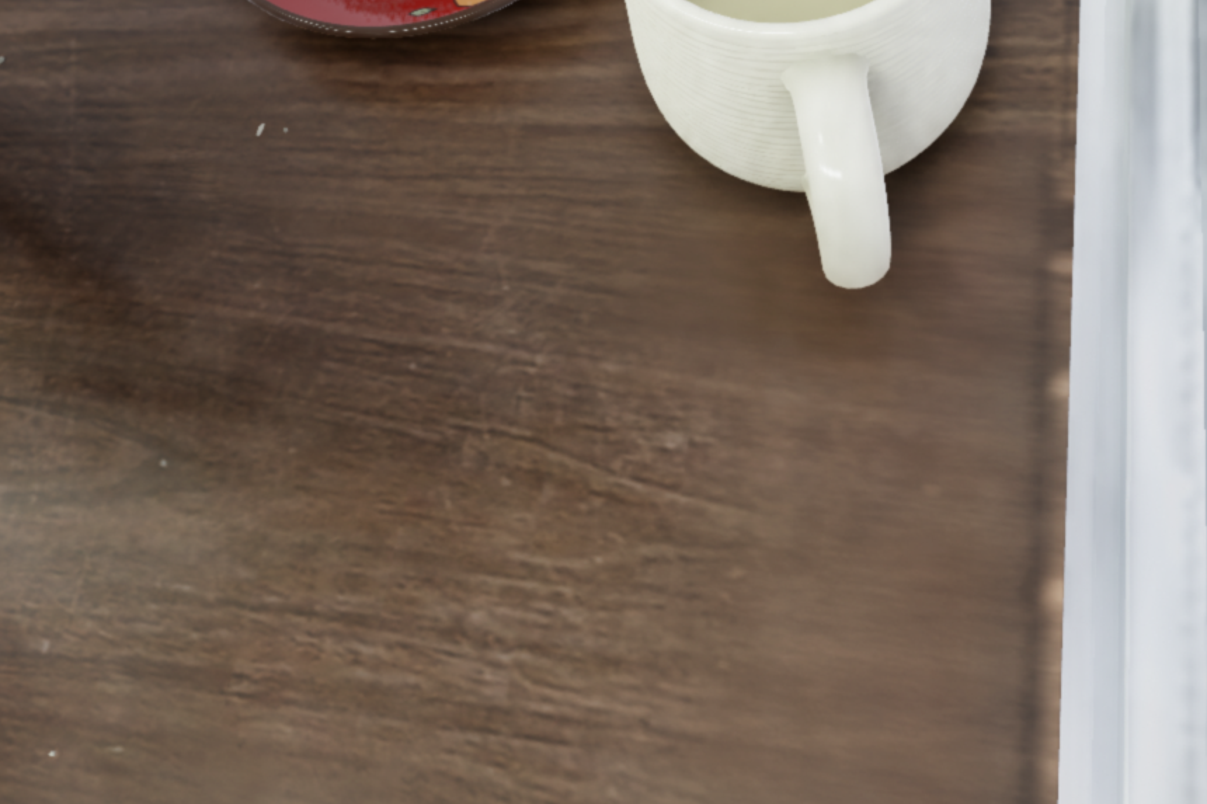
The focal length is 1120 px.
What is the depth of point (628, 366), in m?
0.314
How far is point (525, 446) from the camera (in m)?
0.310
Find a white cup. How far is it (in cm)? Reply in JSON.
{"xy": [800, 49], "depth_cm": 24.8}
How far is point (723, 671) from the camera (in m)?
0.282
